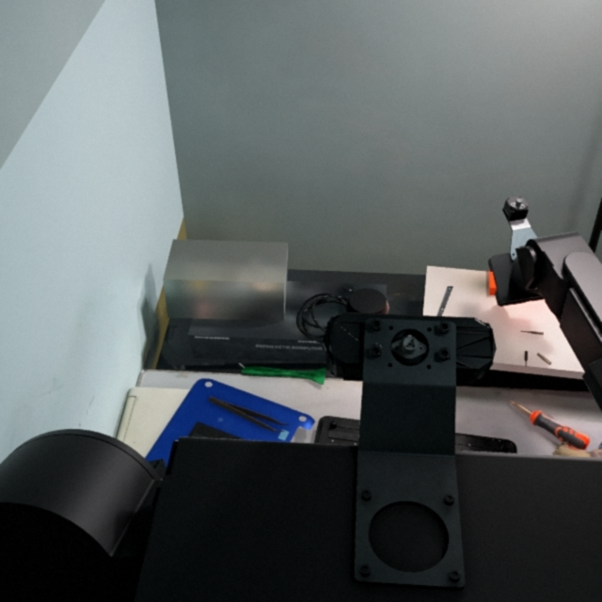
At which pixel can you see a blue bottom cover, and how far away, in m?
[212, 417], 1.092 m

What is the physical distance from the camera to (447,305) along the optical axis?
3.965 ft

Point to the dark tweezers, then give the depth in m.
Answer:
[243, 410], 1.100 m

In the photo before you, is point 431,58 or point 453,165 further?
point 453,165

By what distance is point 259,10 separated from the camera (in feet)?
3.958

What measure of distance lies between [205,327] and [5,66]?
1.807 ft

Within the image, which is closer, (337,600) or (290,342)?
(337,600)

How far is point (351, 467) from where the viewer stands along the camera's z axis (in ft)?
1.444

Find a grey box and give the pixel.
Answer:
(225, 271)

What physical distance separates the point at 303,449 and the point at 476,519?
3.90 inches

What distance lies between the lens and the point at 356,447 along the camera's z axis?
451mm

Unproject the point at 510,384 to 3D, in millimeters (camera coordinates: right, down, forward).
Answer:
(301, 120, 1173)

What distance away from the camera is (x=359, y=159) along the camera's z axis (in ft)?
4.484

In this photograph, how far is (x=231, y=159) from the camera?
138.6 cm

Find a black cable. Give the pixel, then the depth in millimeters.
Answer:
(307,334), 1178 millimeters

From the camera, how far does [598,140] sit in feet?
4.295

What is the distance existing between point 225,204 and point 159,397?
0.448 metres

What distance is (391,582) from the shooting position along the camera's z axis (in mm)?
388

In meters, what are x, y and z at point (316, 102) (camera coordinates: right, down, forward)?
(0.025, -0.317, 1.301)

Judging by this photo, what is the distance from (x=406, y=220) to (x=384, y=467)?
3.427 ft
